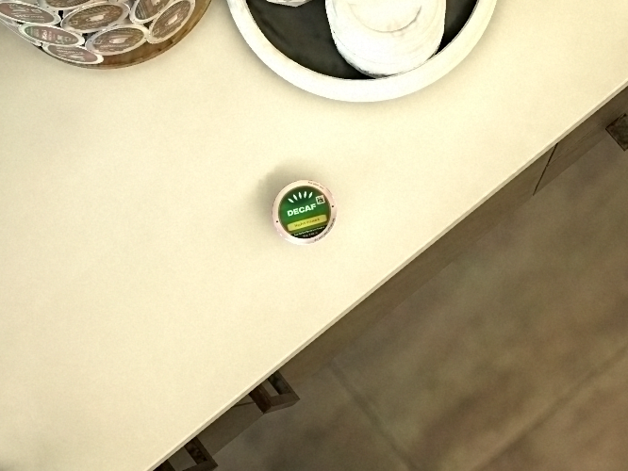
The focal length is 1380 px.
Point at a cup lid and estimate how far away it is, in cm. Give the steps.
Location: (375, 6)
Opposite edges: (325, 1), (446, 1)
Size in pixels = 446 - 325 = 121 px
Real size ~ 9.3 cm
Distance from the camera = focal length * real size / size in pixels = 1380 * 9.3 / 121 = 106.1 cm
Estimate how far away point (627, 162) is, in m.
1.96
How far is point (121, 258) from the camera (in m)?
1.13
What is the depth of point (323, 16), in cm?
113.3
